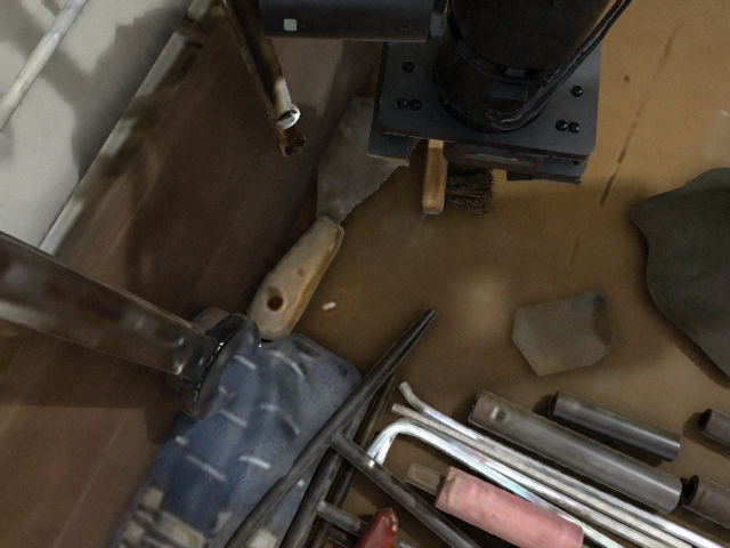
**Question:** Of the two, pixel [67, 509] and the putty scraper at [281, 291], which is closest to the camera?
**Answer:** Pixel [67, 509]

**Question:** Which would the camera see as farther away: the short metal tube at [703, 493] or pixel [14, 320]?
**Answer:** The short metal tube at [703, 493]

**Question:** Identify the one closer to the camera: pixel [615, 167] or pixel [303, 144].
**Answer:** Pixel [303, 144]

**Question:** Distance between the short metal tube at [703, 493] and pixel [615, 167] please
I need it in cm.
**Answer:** 20.2 cm

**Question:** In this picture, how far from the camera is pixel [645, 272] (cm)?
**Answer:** 40.9 cm

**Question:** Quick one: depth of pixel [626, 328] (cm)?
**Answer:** 40.2 cm

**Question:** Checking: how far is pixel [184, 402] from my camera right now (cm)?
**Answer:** 33.4 cm

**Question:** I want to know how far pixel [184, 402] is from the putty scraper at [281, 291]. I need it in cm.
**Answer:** 10.1 cm

